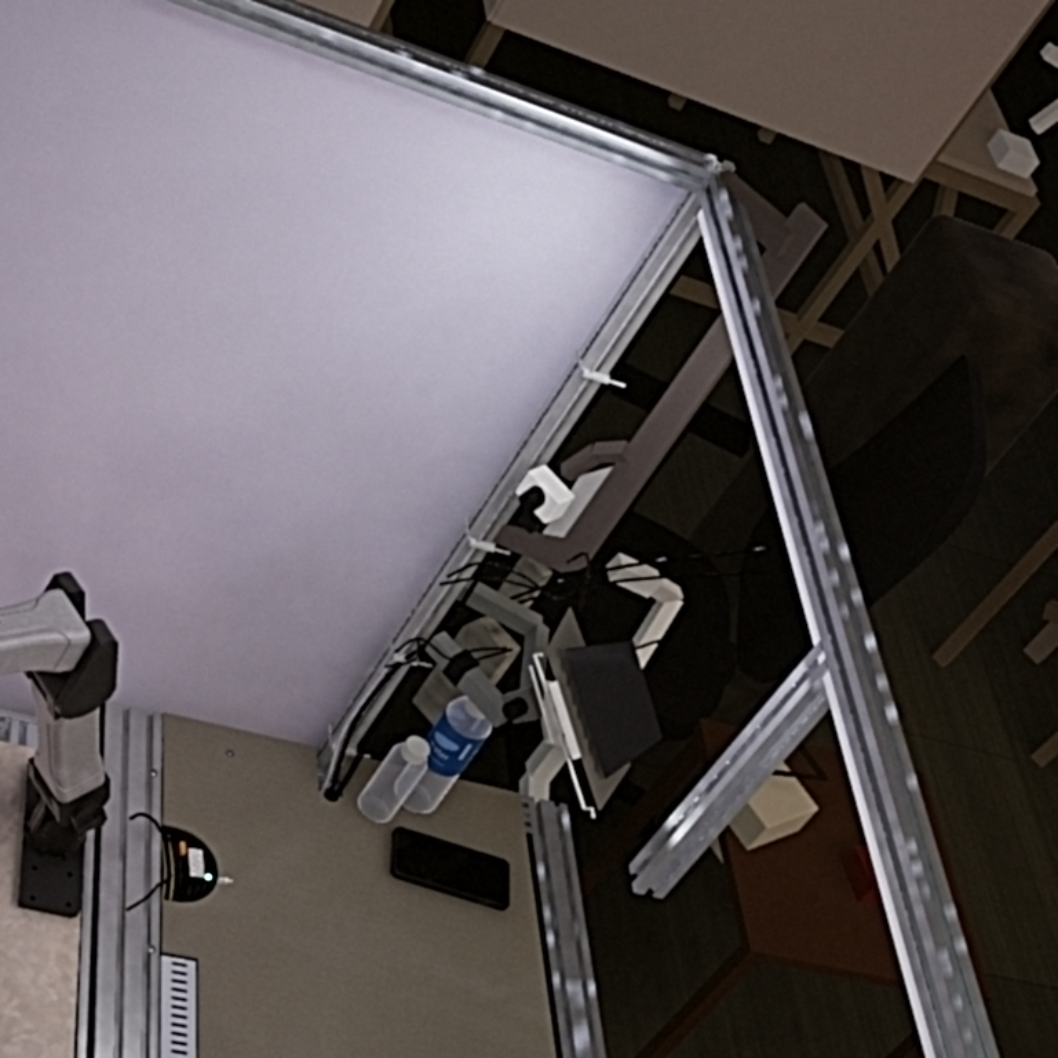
Before the grasp: does the small water bottle @ 398,763 fit within a 0.02 m grip aperture? (Y/N)
=> N
What's the z-distance of the small water bottle @ 398,763 from the camera?
=> 2.6 m
